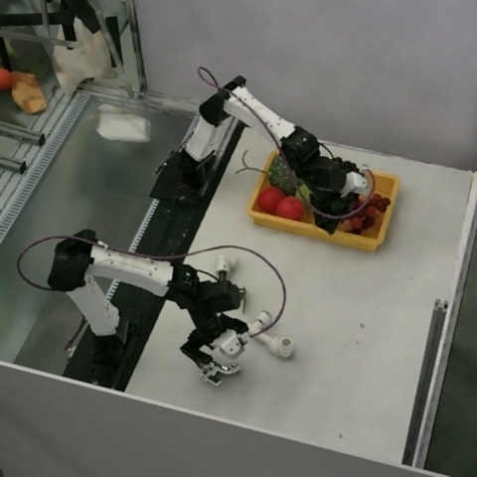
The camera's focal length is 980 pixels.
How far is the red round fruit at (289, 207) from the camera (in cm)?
255.5
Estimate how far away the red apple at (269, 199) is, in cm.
262.5
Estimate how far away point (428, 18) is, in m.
2.522
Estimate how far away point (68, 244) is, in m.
2.090
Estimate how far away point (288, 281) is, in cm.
256.0
